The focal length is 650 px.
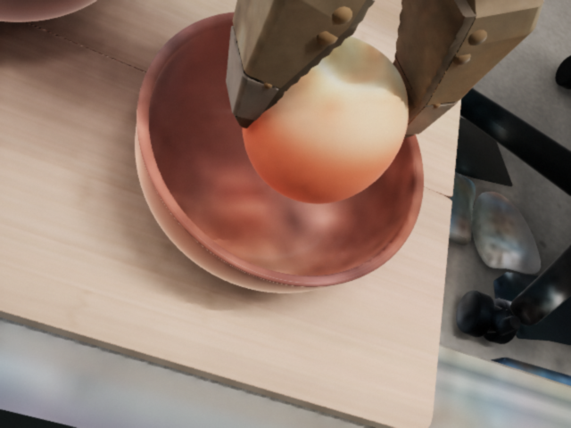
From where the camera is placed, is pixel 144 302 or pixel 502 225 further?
pixel 502 225

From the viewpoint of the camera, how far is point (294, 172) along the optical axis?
0.27m

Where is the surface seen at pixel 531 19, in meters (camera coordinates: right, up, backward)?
(0.085, 0.068, -0.227)

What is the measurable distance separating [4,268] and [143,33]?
155 millimetres

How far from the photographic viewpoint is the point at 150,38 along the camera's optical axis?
1.220 feet

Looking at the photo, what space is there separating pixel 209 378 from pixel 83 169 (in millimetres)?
123

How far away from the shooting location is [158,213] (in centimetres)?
29.2

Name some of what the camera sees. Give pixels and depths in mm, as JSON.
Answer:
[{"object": "round fruit", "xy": [343, 139], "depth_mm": 253}, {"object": "grey rounded blob", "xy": [492, 234], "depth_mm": 992}, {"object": "office chair", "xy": [476, 322], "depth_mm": 886}]

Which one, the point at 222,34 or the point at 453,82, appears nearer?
the point at 453,82

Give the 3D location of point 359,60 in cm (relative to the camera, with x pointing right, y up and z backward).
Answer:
(3.1, 6.4, -27.2)

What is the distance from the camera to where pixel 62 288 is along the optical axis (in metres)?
0.30

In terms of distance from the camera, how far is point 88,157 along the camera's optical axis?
1.089 feet

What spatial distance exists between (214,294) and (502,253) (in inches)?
29.50

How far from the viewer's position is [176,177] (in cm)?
34.0

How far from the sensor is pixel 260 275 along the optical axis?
0.908 feet

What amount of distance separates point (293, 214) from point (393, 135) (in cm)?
10.8

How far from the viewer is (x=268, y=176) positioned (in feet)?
0.91

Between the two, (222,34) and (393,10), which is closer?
(222,34)
